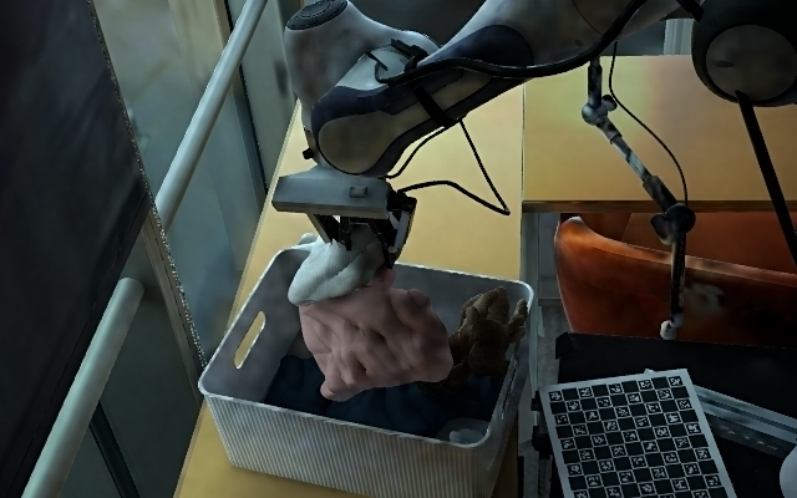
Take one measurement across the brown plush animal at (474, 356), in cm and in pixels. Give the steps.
Real size ≈ 14.9 cm
Endpoints: (452, 393), (509, 299)
Size in the image = √((509 - 452)² + (393 - 299)²) = 110 px
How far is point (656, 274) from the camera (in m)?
1.592
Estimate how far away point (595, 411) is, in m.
1.327
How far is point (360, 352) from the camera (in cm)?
125.0
